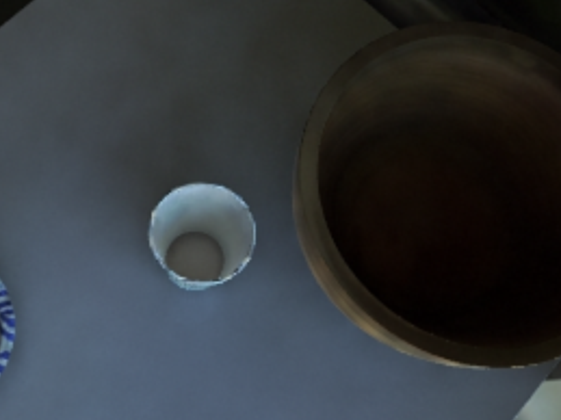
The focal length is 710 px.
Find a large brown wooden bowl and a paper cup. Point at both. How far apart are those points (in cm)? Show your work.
Large brown wooden bowl: at (471, 241), depth ≈ 70.7 cm
Paper cup: at (213, 234), depth ≈ 69.7 cm
Offset in the image plane ≈ 25.8 cm
Depth offset = 70.7 - 69.7 = 1.0 cm
Total distance = √(offset in the image plane² + depth offset²) = √(25.8² + 1.0²) = 25.8 cm
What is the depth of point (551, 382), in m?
0.71
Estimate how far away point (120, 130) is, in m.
0.73
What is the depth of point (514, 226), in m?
0.71
